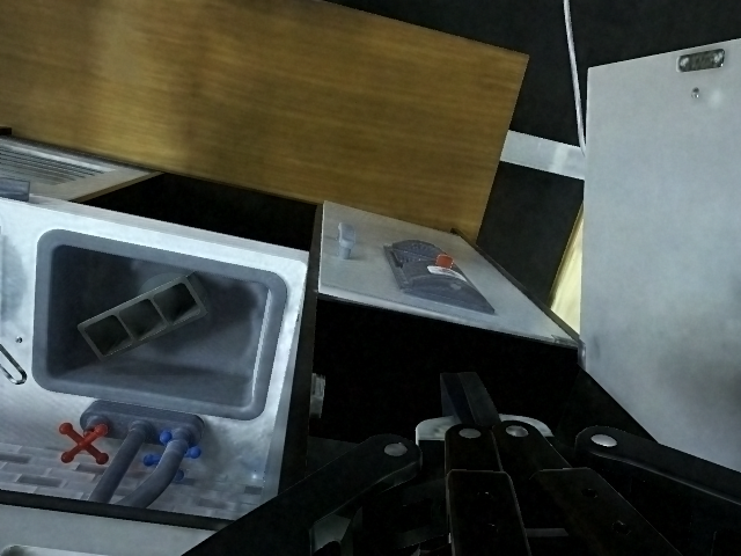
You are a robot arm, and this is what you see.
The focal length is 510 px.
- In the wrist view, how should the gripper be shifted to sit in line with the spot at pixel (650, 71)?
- 16.4 cm to the right and 14.1 cm up.
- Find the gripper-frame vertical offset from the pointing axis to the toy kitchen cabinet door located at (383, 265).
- 3.5 cm down.
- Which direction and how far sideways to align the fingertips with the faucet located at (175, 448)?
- 20.3 cm to the left.
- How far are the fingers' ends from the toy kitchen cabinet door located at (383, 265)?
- Around 44.7 cm.
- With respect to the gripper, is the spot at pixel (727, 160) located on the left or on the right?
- Right.
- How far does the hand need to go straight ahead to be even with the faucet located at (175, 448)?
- Around 27.5 cm.
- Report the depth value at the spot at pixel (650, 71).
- Around 34.2 cm.
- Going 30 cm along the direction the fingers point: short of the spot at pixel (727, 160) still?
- No.
